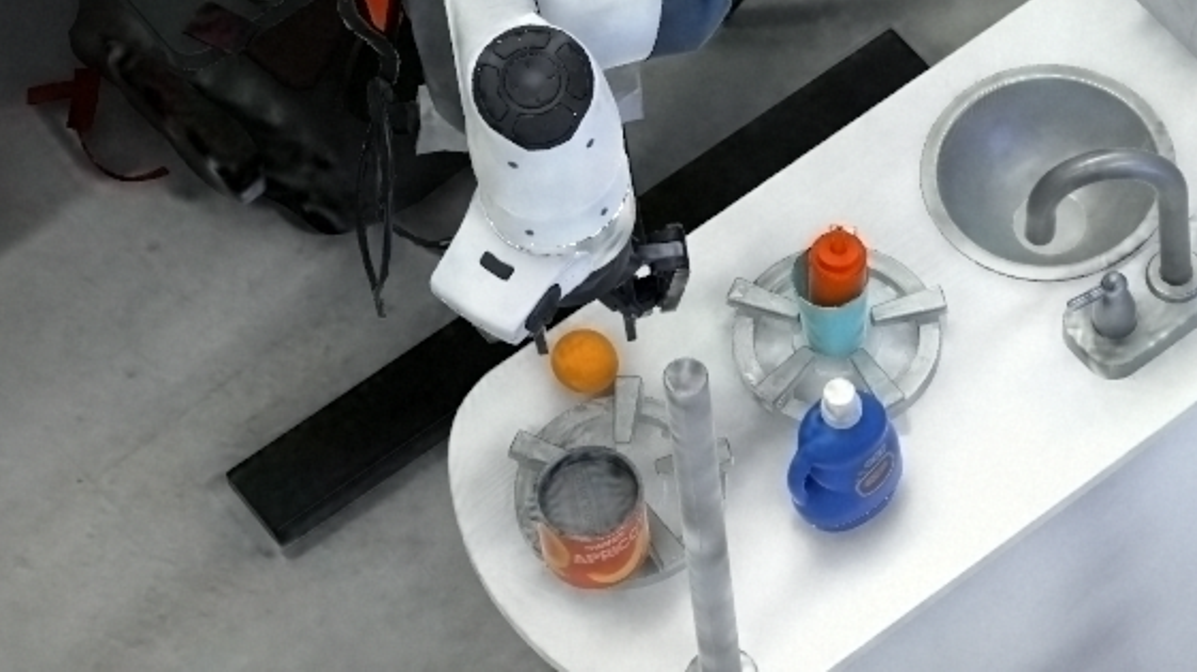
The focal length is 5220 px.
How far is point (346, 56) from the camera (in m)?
3.862
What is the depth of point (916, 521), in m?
3.200
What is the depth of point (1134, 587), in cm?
339.0
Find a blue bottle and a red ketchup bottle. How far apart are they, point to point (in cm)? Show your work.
Blue bottle: at (837, 483), depth ≈ 314.8 cm
Red ketchup bottle: at (837, 267), depth ≈ 318.1 cm
Difference across the image ≈ 12.8 cm
Depth difference = 318.1 - 314.8 = 3.3 cm
Total distance = sqrt(difference across the image^2 + depth difference^2) = sqrt(12.8^2 + 3.3^2) = 13.2 cm
